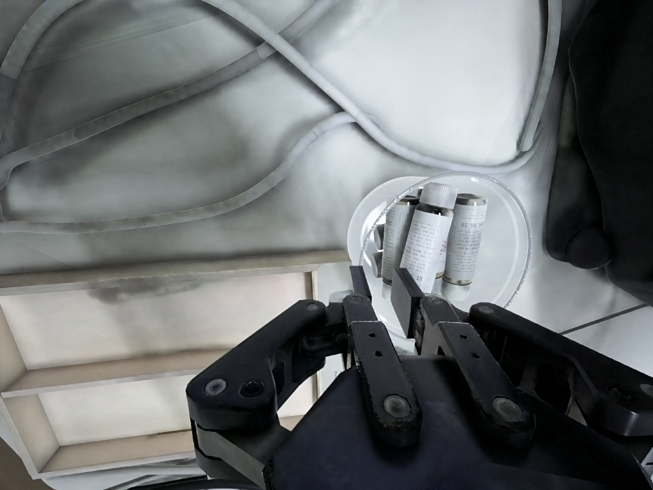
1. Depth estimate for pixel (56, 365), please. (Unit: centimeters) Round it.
25 cm
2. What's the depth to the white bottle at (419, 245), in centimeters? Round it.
19 cm
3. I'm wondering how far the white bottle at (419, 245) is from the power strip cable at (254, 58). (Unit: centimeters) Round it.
16 cm
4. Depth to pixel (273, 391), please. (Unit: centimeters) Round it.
8 cm
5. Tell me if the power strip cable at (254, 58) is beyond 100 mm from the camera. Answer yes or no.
yes
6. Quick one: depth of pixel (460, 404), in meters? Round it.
0.08 m
